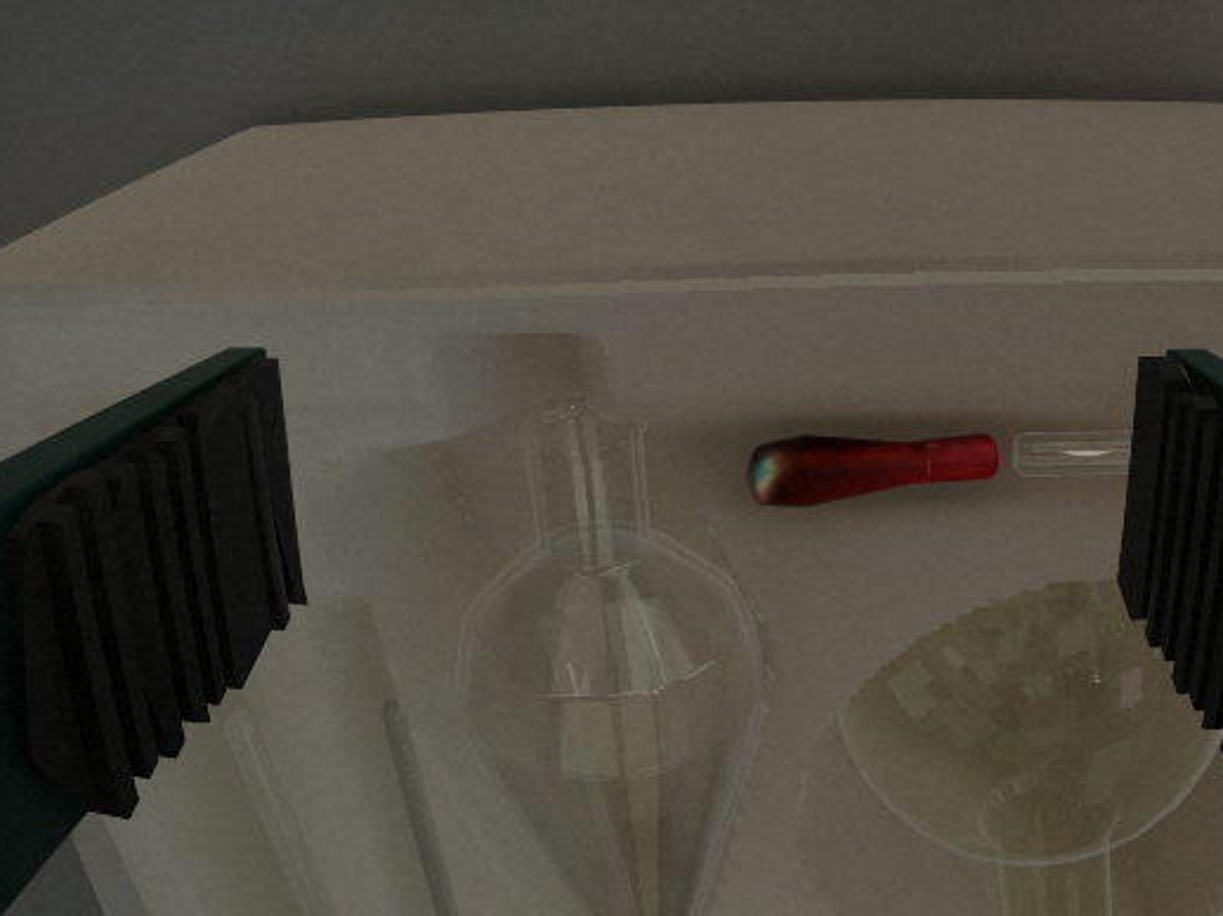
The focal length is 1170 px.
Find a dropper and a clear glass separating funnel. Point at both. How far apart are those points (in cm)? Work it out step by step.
Dropper: at (1068, 459), depth ≈ 18.0 cm
Clear glass separating funnel: at (591, 662), depth ≈ 17.6 cm
Difference in the image plane ≈ 8.1 cm
Depth difference = 18.0 − 17.6 = 0.4 cm
Total distance = √(difference in the image plane² + depth difference²) = √(8.1² + 0.4²) = 8.1 cm
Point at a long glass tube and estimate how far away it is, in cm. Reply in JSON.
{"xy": [402, 759], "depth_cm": 19.9}
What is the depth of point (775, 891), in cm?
21.2
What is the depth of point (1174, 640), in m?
0.09
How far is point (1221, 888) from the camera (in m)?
0.22
